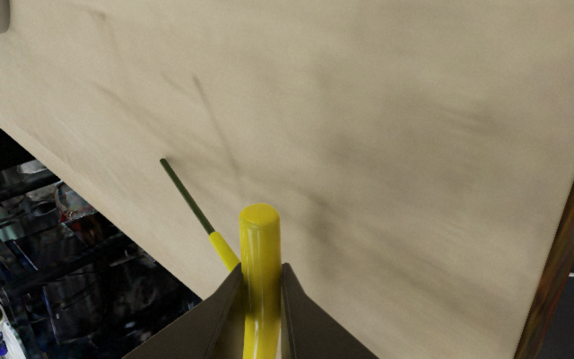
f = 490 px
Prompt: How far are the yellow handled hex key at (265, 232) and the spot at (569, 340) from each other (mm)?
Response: 1213 mm

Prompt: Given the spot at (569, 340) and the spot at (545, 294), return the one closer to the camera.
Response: The spot at (545, 294)

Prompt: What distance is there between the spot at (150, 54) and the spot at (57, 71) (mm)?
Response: 125 mm

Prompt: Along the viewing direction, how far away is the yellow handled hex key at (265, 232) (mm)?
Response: 146 mm

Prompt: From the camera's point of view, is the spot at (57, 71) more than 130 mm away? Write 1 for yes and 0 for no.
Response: 1

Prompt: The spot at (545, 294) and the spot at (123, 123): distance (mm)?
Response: 217 mm

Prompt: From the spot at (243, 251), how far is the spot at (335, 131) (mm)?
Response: 47 mm

